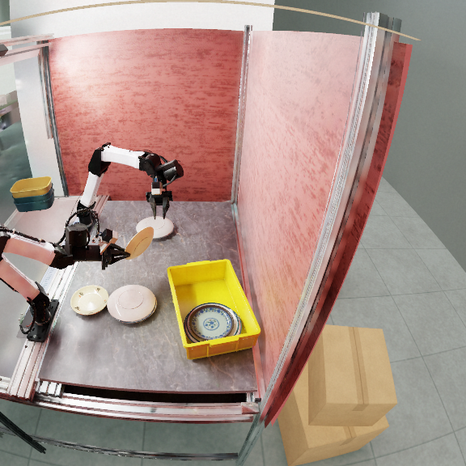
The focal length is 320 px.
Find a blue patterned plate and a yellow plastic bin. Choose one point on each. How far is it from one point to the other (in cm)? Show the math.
Blue patterned plate: at (200, 323), depth ≈ 104.9 cm
Yellow plastic bin: at (212, 282), depth ≈ 123.7 cm
Offset in the image plane ≈ 11.7 cm
Depth offset = 123.7 - 104.9 = 18.8 cm
Distance = sqrt(offset in the image plane^2 + depth offset^2) = sqrt(11.7^2 + 18.8^2) = 22.1 cm
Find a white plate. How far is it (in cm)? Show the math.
Location: (122, 298)
Opposite edges: (107, 303), (155, 303)
Apparent size = 155 - 107 = 48 px
True size ≈ 17.5 cm
Distance from the camera = focal length * true size / apparent size = 320 * 17.5 / 48 = 116.7 cm
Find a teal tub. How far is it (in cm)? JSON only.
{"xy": [19, 206], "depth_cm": 153.5}
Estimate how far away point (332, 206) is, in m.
0.437
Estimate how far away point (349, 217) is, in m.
0.423
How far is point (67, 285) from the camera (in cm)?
117.2
